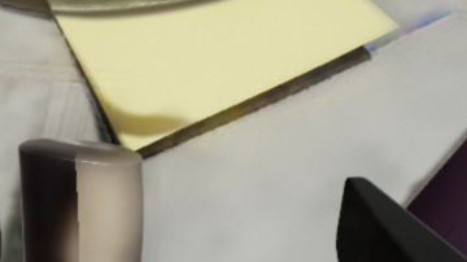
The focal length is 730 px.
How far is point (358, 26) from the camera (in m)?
0.191
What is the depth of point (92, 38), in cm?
20.2
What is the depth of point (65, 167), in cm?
18.0
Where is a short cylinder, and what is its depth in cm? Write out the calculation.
Position in the image: (97, 258)
Opposite edges: (22, 229), (143, 229)
Size in the image = 143 - 22 = 121 px
Actual size ≈ 3.1 cm
Distance from the camera = focal length × actual size / size in the image = 730 × 3.1 / 121 = 18.7 cm
